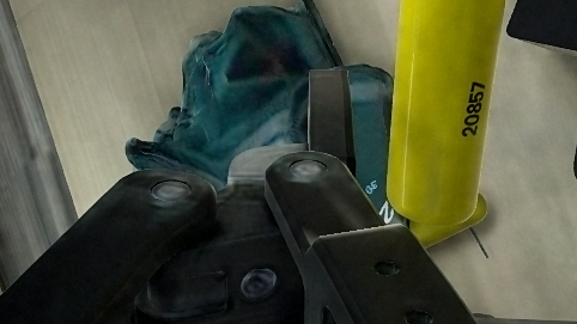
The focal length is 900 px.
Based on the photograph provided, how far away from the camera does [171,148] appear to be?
0.43 m

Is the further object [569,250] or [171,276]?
[569,250]

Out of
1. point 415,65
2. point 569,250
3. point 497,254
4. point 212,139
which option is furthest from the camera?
point 212,139

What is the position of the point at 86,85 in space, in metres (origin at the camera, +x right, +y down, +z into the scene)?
(-0.128, -0.049, 0.570)

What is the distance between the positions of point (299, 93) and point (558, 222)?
0.401ft

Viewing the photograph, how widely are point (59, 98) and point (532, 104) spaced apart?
343mm

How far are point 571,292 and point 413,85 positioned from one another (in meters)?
0.23

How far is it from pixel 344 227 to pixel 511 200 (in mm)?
280

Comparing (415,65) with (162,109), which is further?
(162,109)

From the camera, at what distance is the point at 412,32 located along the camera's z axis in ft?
0.52

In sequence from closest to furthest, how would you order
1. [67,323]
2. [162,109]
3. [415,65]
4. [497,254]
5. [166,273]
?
[67,323] → [166,273] → [415,65] → [497,254] → [162,109]

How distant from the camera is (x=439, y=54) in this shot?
0.16 meters

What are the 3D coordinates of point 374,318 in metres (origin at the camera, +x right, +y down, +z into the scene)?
(0.008, 0.015, 0.087)

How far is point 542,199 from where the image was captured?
366 mm

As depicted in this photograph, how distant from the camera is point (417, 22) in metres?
0.16

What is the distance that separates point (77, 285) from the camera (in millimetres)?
99

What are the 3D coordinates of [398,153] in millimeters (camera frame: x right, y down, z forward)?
(21, -2, 172)

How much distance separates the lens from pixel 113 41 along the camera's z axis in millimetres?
541

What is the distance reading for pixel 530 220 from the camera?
1.219ft

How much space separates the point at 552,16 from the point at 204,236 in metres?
0.21

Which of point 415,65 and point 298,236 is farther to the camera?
point 415,65

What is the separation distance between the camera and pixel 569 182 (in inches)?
14.02
